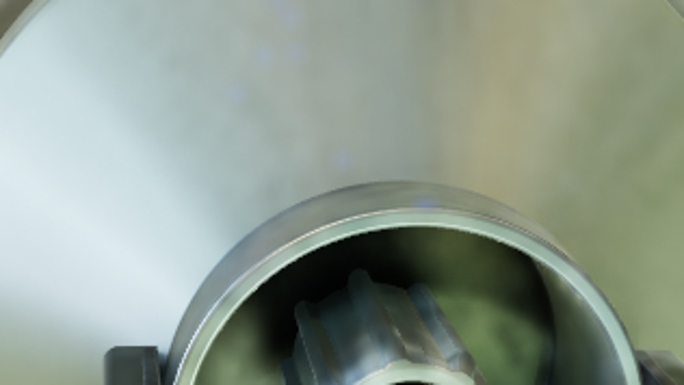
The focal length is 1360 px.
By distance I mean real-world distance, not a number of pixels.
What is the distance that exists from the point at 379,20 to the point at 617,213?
38 millimetres

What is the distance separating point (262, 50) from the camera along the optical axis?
0.171 metres

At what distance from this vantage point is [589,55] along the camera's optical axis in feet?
0.597

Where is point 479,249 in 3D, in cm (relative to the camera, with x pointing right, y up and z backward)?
(1.8, -0.8, -18.2)

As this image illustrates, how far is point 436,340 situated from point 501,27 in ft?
0.138

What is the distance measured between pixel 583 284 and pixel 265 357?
1.85 inches

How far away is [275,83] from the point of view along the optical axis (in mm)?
168

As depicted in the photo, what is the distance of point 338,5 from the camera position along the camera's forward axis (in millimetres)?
174

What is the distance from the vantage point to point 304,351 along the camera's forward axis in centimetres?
17.5

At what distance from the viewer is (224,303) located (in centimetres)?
15.0

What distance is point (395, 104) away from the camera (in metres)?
0.166

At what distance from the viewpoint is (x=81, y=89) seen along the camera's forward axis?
176 millimetres

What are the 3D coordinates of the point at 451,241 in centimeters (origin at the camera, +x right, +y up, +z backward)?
(1.4, -0.6, -18.1)

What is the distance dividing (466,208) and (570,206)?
21mm

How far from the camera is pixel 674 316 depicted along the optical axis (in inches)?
7.22

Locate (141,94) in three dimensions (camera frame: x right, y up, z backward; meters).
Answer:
(-0.026, 0.013, -0.173)

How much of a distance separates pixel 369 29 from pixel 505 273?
0.038 meters
